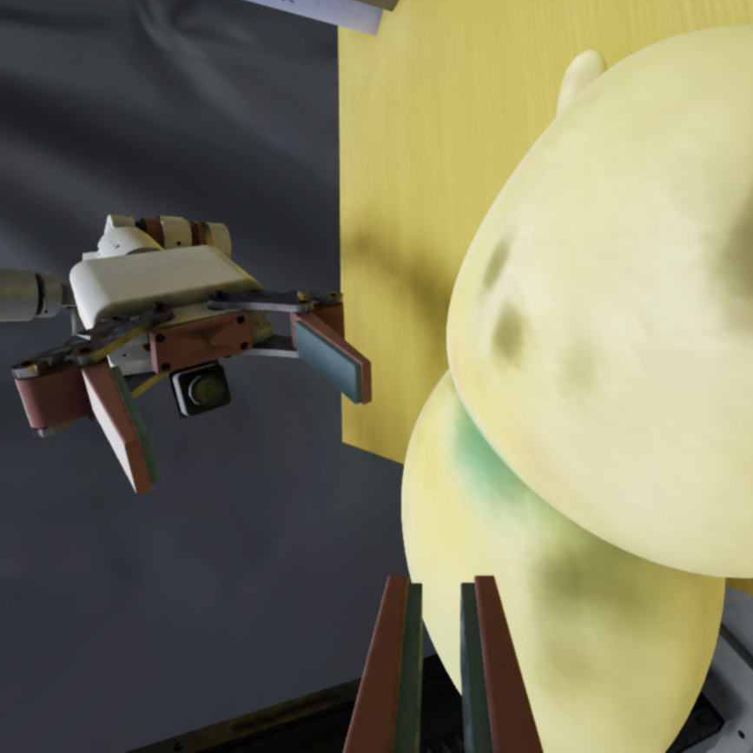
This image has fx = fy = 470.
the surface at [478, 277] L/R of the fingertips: Right.
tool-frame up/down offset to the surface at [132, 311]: Up 4.8 cm.
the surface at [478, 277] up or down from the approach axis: Up.
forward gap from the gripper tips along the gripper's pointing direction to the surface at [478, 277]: 4.8 cm.
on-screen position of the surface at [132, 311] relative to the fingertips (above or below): Above.
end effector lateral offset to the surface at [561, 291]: Right 2.7 cm.
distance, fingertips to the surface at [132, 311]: 21.6 cm.
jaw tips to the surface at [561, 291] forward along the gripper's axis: 1.6 cm.
